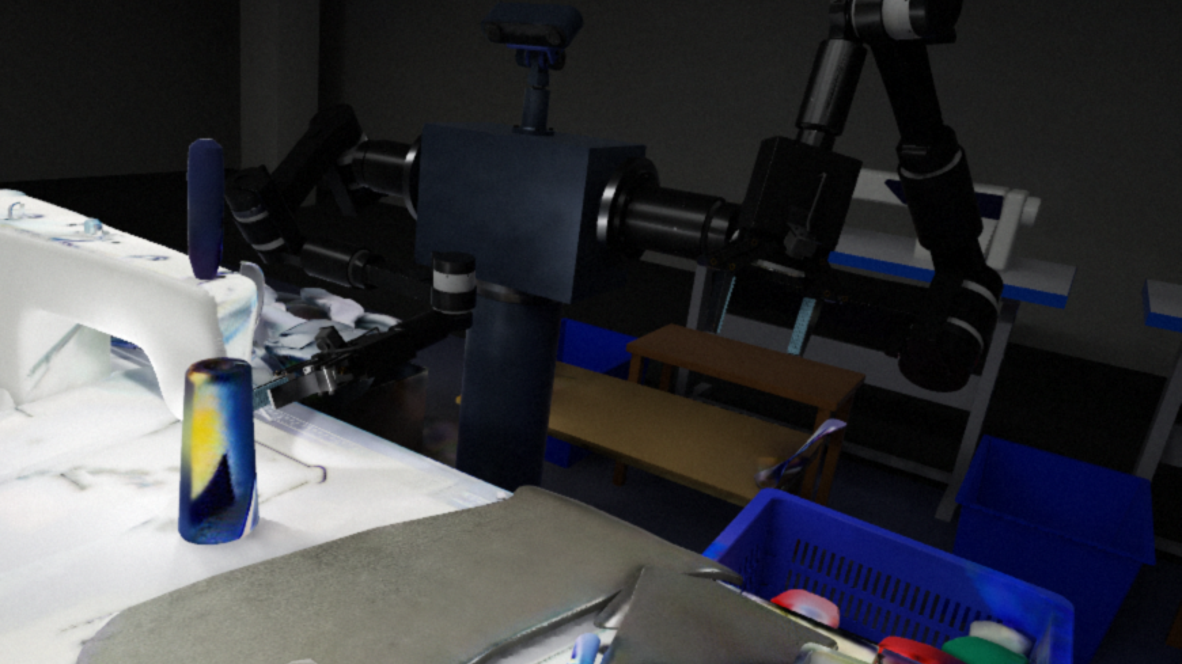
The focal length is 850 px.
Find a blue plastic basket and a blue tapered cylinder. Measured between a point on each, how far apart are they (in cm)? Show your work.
Blue plastic basket: pixel (771, 512), depth ≈ 135.8 cm
Blue tapered cylinder: pixel (231, 446), depth ≈ 80.1 cm
Offset in the image plane ≈ 71.2 cm
Depth offset = 135.8 - 80.1 = 55.7 cm
Straight-line distance = sqrt(offset in the image plane^2 + depth offset^2) = sqrt(71.2^2 + 55.7^2) = 90.4 cm
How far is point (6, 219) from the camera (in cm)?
102.0
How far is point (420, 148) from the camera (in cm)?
139.7
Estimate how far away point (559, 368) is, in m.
2.21
